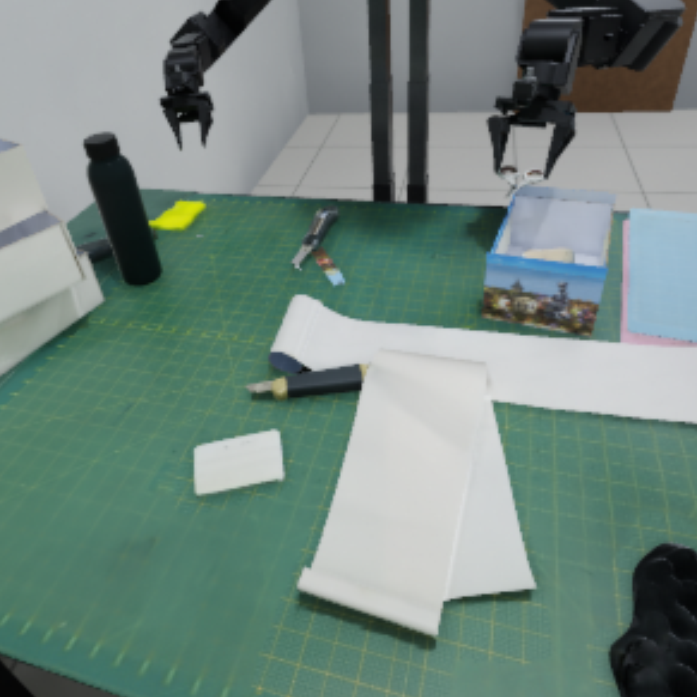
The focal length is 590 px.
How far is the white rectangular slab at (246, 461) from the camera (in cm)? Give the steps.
Actual size ≈ 10.1 cm
Endpoints: (194, 472), (282, 454)
Size in pixels = sqrt((282 - 194)^2 + (472 - 454)^2) = 90 px
Distance = focal length * actual size / size in pixels = 590 * 10.1 / 90 = 66.2 cm
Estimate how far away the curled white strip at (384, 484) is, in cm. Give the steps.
Actual size ≈ 12.8 cm
Endpoints: (340, 475), (461, 500)
Size in pixels = sqrt((461 - 340)^2 + (500 - 475)^2) = 124 px
Distance = focal length * actual size / size in pixels = 590 * 12.8 / 124 = 60.9 cm
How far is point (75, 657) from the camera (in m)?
0.520
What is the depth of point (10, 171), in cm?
77.9
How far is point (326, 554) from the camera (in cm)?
56.8
